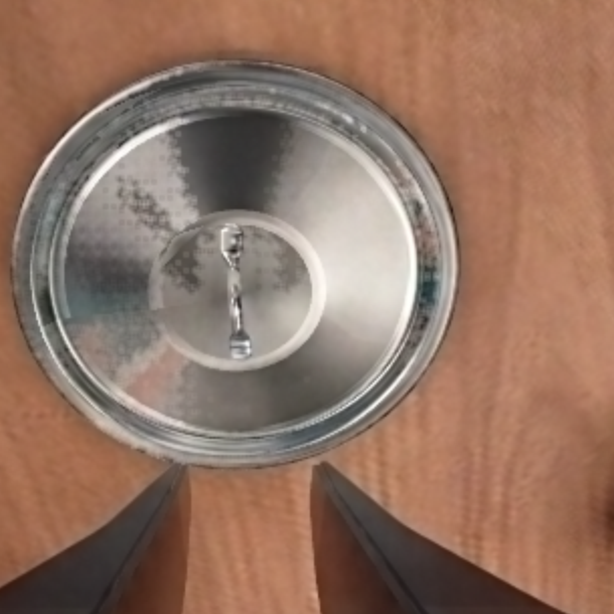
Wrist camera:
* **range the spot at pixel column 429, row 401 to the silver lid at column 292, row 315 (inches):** 1.8
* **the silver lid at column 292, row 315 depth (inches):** 6.3
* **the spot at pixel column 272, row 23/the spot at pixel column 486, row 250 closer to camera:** spot at pixel column 272, row 23
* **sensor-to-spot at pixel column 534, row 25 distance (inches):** 5.6
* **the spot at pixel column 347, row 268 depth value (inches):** 6.2
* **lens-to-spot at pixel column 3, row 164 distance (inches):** 5.6
